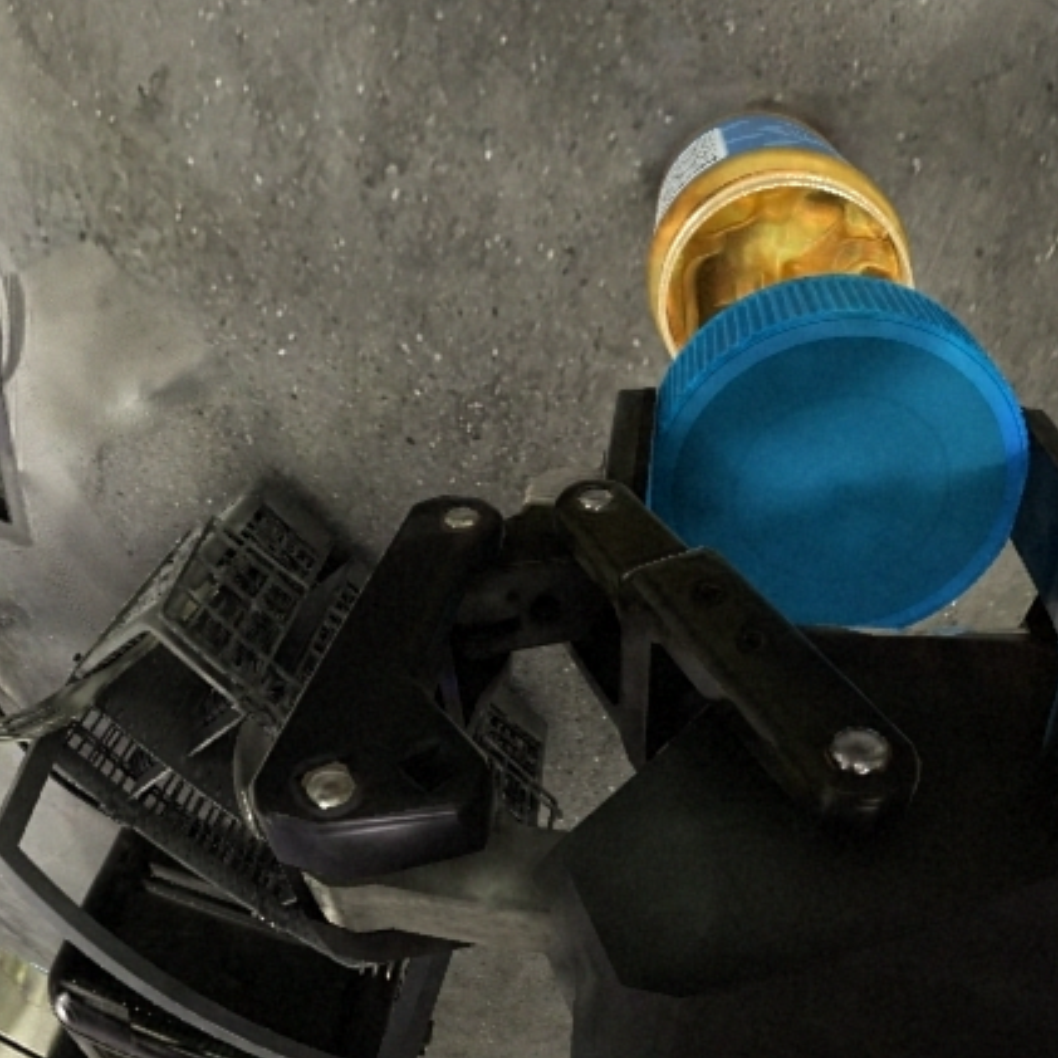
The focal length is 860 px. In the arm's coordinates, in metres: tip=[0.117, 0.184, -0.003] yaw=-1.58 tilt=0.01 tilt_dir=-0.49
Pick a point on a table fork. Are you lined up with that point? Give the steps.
Table fork: at (74, 694)
Spot straight below the gripper: (790, 308)
Gap right in the image ≈ -0.269 m
Gap up in the image ≈ -0.155 m
Image right, in the arm's axes = (cos(yaw), sin(yaw)) = (cos(-1.58), sin(-1.58)) = (-0.009, -1.000)
Image up, in the arm's axes = (-sin(yaw), cos(yaw)) = (1.000, -0.009)
Move = gap right · image right + gap up · image up = -0.269 · (-0.009, -1.000) + (-0.155) · (1.000, -0.009) = (-0.153, 0.270) m
Target = tip + move = (0.117, 0.184) + (-0.153, 0.270) = (-0.036, 0.454) m
Length of the move = √((-0.153)² + 0.270²) = 0.310 m
Lined up (within 0.02 m)? 0.310 ≥ 0.02, so no
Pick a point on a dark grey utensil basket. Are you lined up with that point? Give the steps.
Dark grey utensil basket: at (187, 727)
Spot straight below the gripper: (790, 308)
Gap right in the image ≈ -0.246 m
Gap up in the image ≈ -0.205 m
Image right, in the arm's axes = (cos(yaw), sin(yaw)) = (cos(-1.58), sin(-1.58)) = (-0.009, -1.000)
Image up, in the arm's axes = (-sin(yaw), cos(yaw)) = (1.000, -0.009)
Move = gap right · image right + gap up · image up = -0.246 · (-0.009, -1.000) + (-0.205) · (1.000, -0.009) = (-0.203, 0.248) m
Target = tip + move = (0.117, 0.184) + (-0.203, 0.248) = (-0.086, 0.432) m
Length of the move = √((-0.203)² + 0.248²) = 0.320 m
Lined up (within 0.02 m)? 0.320 ≥ 0.02, so no
